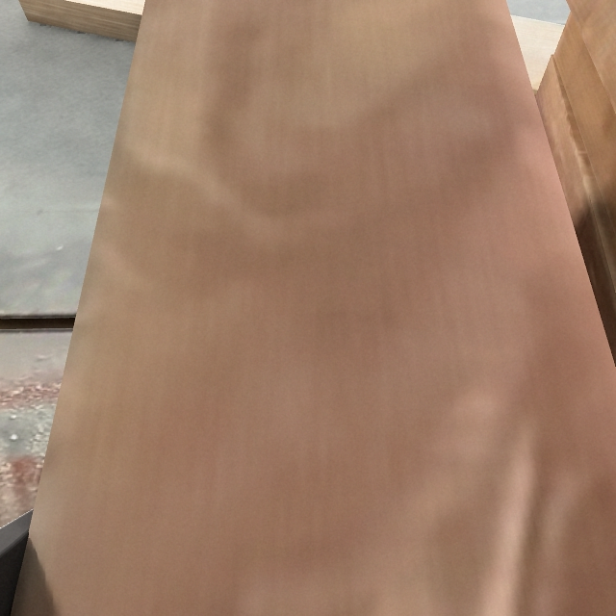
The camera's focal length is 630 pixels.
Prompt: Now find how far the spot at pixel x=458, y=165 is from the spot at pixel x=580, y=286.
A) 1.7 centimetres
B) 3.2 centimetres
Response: B)

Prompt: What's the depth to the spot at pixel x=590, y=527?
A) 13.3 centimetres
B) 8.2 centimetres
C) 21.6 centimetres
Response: B)

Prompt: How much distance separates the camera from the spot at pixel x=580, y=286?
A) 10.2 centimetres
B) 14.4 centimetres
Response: A)

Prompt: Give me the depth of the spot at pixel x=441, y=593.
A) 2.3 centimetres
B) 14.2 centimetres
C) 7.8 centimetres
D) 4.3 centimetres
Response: C)

